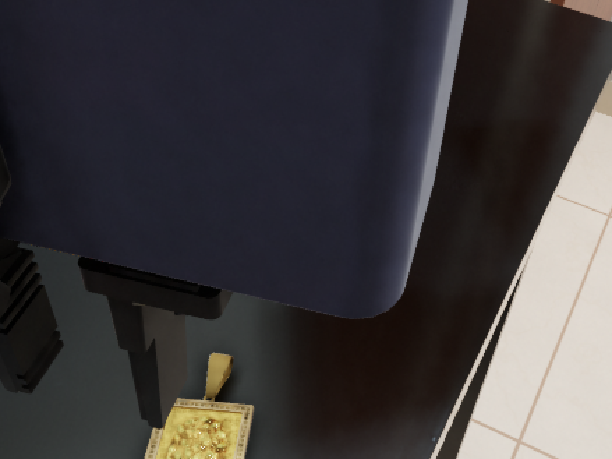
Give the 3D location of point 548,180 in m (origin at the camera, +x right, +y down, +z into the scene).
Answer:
(0.144, -0.029, 0.438)

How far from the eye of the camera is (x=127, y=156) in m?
0.109

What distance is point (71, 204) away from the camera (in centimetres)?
12.0

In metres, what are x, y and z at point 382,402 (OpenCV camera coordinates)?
(0.033, 0.075, 0.327)

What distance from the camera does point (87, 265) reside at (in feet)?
0.455

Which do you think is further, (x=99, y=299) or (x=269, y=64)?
(x=99, y=299)

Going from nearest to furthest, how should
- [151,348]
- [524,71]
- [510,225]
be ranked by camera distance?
[151,348] < [510,225] < [524,71]

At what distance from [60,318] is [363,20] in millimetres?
302

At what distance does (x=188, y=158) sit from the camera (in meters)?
0.106

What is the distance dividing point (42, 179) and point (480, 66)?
45.0 centimetres

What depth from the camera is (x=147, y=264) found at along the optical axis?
12.5cm

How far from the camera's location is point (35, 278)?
0.190 metres

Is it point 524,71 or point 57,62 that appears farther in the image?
point 524,71

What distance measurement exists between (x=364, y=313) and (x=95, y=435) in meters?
0.227

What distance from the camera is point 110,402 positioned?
0.325 meters

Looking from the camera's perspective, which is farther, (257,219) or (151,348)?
(151,348)

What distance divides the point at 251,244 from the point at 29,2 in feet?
0.140

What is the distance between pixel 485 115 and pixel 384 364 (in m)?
0.212

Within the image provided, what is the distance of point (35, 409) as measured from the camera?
0.322m

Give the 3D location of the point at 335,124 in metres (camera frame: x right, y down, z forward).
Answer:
(0.004, -0.013, 0.095)

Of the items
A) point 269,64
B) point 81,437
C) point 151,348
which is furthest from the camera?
point 81,437

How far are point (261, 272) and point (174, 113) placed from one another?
1.14 inches

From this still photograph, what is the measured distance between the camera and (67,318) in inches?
14.00
